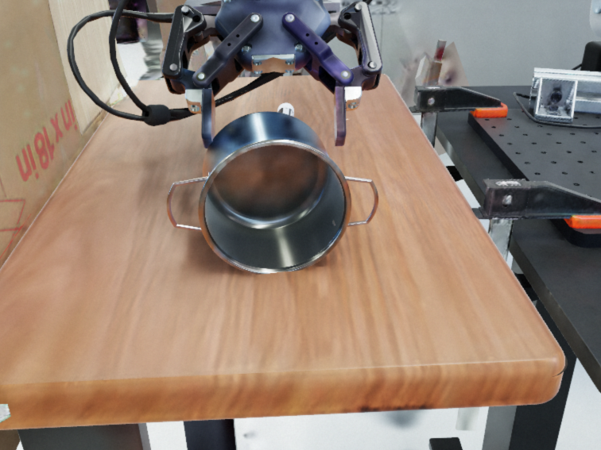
1. Find which of the orange black clamp seen at (521,205) and point (65,75) lies farther from the camera.
A) the orange black clamp seen at (521,205)
B) point (65,75)
B
2. In the actual world, the orange black clamp seen at (521,205) is how far from the silver metal container seen at (277,180)?
A) 18.7 cm
B) 13.1 cm
A
3. Find the distance between the silver metal container seen at (277,180) and the camera.
A) 9.3 cm
B) 46.6 cm
C) 27.2 cm
D) 15.9 cm
B
4. Less than 20 cm from the camera: is that where point (432,225) is?
A) No
B) Yes
A
5. Looking at this photo, is point (440,355) farther from the camera than point (40,205)?
A) Yes
B) No
B
